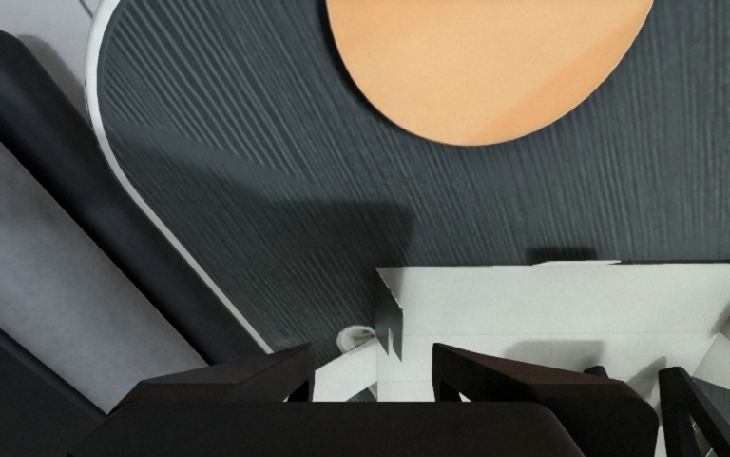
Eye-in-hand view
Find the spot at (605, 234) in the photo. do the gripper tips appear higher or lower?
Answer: Lower
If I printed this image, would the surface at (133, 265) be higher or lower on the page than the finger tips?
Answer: Higher
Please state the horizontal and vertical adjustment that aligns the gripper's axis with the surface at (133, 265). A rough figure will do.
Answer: Left 20 centimetres; down 2 centimetres
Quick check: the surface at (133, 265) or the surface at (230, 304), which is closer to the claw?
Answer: The surface at (230, 304)
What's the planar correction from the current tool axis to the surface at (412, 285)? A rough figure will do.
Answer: Right 2 centimetres; up 2 centimetres
